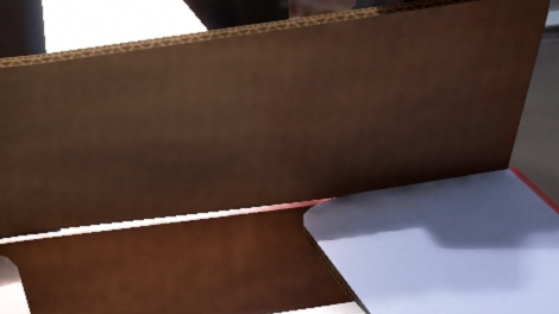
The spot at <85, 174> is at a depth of 68.7 centimeters.
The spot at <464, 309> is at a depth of 61.5 centimeters.
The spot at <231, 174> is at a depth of 70.9 centimeters.
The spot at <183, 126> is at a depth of 68.0 centimeters.
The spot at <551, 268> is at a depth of 65.1 centimeters.
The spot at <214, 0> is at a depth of 143.4 centimeters.
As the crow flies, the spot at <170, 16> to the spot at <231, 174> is 83.2 centimeters.
